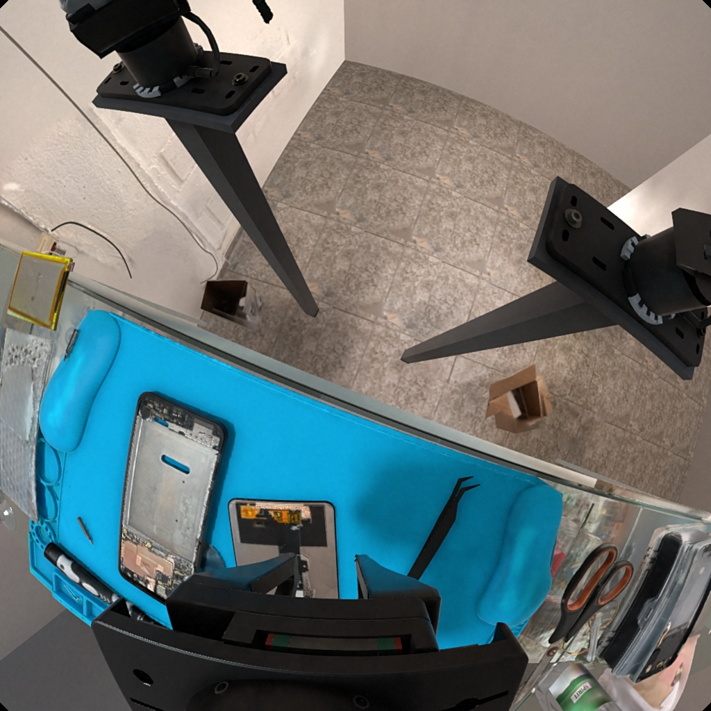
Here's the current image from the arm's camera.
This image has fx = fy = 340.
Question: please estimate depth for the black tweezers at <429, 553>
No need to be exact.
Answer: I'd estimate 20 centimeters.

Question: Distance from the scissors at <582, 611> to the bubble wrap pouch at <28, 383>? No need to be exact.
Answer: 54 centimeters

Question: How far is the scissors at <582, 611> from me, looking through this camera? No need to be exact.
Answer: 20 centimeters or so.

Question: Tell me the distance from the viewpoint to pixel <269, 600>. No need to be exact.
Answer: Its depth is about 7 centimeters.

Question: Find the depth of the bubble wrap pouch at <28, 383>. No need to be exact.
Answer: Maybe 20 centimeters.

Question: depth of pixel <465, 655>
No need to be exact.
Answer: Depth: 5 centimeters.

